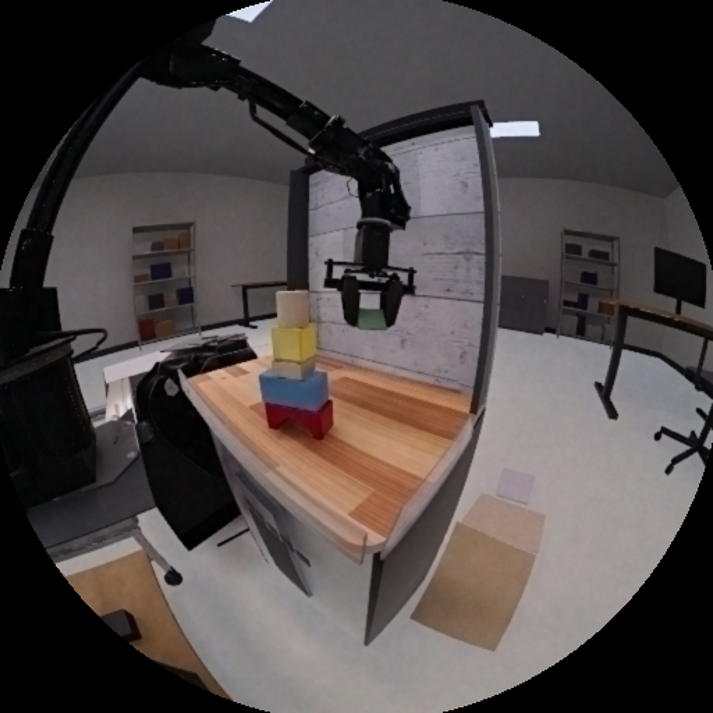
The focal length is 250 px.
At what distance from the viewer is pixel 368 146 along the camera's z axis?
7.64 inches

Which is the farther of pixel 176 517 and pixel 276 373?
pixel 176 517

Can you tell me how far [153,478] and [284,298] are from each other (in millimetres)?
573

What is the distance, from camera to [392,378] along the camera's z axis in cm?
36.6

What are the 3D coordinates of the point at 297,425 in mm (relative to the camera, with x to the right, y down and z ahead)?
(-60, 70, 245)

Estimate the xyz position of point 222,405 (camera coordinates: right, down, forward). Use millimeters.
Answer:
(-166, 61, 277)

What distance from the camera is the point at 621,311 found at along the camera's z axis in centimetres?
99.8

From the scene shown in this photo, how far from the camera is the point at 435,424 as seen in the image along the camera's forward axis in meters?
0.244

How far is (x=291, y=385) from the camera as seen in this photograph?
0.212m

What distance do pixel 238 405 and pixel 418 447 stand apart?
0.692 ft

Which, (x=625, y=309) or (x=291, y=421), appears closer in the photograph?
(x=291, y=421)

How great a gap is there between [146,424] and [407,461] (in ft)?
1.108

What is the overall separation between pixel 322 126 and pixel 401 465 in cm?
31.0

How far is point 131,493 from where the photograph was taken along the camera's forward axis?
0.349ft

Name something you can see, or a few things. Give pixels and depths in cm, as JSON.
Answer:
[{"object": "natural wood cylinder", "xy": [291, 307], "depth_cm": 19.5}, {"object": "red arch block", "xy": [276, 419], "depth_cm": 22.9}, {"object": "green triangle", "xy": [378, 322], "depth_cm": 25.7}, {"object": "blue block", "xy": [279, 393], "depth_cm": 21.9}, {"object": "beige block", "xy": [279, 368], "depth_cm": 21.2}, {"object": "yellow block", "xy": [297, 339], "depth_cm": 20.2}]

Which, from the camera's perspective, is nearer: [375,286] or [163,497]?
[375,286]

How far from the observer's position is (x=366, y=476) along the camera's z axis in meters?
0.175

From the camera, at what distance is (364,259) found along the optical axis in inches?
9.49
